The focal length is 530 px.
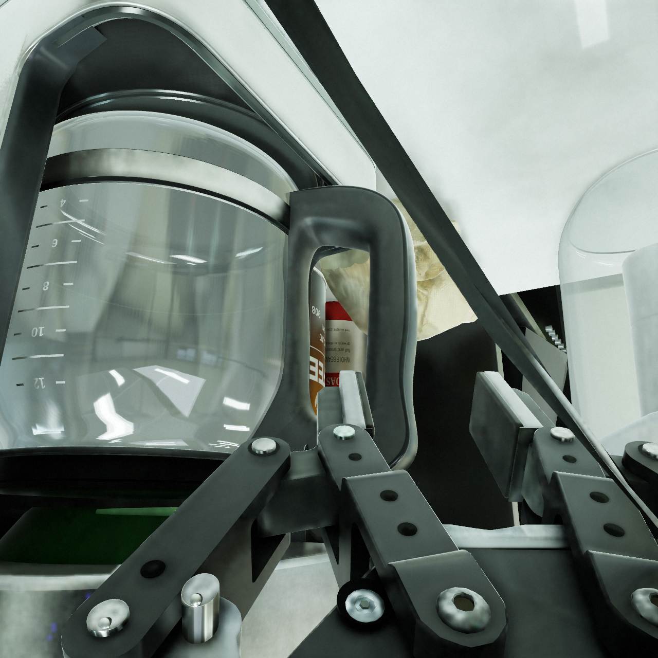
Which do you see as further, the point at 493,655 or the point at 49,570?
the point at 49,570

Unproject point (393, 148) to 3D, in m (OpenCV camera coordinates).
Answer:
(0.005, -0.014, 0.042)

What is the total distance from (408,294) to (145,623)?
0.557 feet

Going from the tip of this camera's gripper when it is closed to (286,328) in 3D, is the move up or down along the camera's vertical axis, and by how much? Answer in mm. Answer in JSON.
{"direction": "up", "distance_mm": 23}

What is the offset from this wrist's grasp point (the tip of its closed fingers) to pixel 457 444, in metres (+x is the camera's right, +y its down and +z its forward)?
(0.103, 0.096, 0.373)

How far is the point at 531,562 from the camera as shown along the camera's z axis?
8.8 centimetres

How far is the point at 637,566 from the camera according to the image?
0.076 m

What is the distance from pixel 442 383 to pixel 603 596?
50.5cm

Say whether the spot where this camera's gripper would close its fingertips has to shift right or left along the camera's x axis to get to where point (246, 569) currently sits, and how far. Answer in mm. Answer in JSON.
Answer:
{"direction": "left", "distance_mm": 44}

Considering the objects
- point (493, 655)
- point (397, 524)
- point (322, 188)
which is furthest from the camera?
point (322, 188)

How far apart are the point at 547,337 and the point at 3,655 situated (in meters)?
1.440

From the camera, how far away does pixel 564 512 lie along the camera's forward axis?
0.094 metres

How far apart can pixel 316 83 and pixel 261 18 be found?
1.82 inches

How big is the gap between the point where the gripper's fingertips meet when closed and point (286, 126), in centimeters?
13.9

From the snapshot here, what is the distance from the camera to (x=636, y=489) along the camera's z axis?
0.115 metres

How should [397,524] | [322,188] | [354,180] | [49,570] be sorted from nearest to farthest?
[397,524], [49,570], [322,188], [354,180]

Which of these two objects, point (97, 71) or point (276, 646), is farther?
point (97, 71)

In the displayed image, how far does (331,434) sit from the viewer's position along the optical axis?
0.402ft

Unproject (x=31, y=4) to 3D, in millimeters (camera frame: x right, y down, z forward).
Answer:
(-116, -126, 206)

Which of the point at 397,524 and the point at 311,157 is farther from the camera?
the point at 311,157

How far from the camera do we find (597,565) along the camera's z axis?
7.6 centimetres

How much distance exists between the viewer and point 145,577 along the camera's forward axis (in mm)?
82

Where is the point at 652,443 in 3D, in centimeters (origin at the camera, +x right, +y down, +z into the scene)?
(7.4, 2.6, 12.1)

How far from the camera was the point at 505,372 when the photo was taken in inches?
39.93

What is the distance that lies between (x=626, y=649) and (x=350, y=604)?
0.119 feet

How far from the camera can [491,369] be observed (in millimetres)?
547
